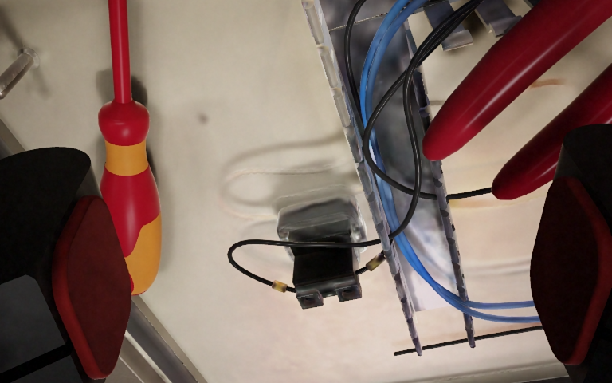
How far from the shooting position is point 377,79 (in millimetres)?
208

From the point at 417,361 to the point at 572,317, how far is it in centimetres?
25.0

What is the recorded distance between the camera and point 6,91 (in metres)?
0.187

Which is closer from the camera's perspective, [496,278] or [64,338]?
[64,338]

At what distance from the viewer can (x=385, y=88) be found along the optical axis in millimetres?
210

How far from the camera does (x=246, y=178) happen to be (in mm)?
243

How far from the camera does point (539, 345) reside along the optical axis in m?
0.318

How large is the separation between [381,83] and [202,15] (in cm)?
7.5

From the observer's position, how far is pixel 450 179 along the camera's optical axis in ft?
0.786

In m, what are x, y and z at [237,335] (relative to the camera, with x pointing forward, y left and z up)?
(0.320, 0.043, -0.090)

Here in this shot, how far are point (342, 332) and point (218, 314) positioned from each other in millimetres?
76

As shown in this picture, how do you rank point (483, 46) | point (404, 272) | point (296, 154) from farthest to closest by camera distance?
point (404, 272) > point (296, 154) > point (483, 46)

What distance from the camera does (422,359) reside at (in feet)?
1.082

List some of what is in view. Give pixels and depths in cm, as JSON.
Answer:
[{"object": "black wire", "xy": [529, 328], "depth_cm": 30.2}, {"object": "red handled cutting pliers", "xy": [547, 37], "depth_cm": 13.2}]

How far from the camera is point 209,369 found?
344mm

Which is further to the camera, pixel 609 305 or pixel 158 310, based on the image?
pixel 158 310

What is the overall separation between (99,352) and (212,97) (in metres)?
0.136

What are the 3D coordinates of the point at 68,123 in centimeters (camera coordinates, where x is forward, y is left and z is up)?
(22.6, 10.5, 3.0)
